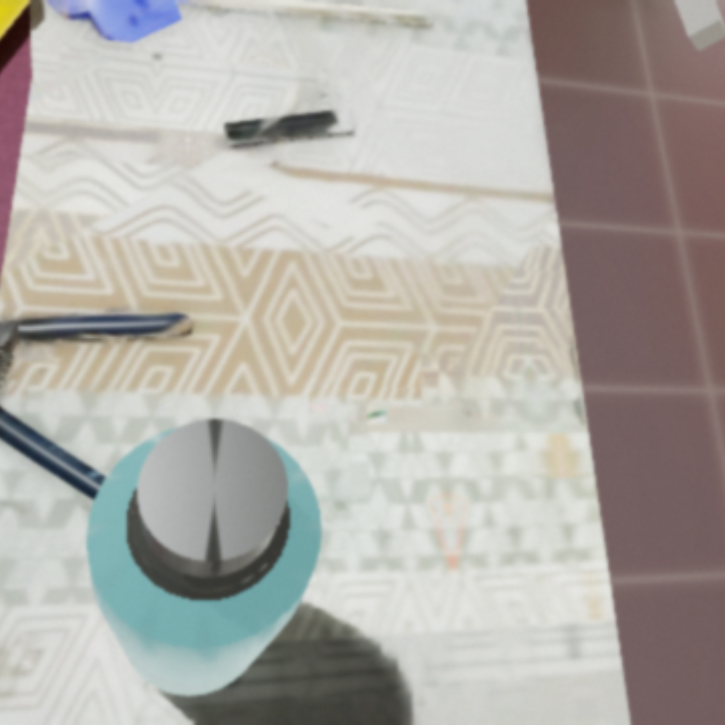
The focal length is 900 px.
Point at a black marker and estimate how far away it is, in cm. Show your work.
Pixel: (262, 131)
Edges: (223, 133), (352, 119)
Apparent span = √((352 − 223)² + (133 − 119)²) = 130 px
Actual span ≈ 9.9 cm
Distance from the camera = focal length × actual span / apparent span = 900 × 9.9 / 130 = 68.5 cm
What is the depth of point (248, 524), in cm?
25.9
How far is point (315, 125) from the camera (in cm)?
69.6
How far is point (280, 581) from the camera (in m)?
0.302
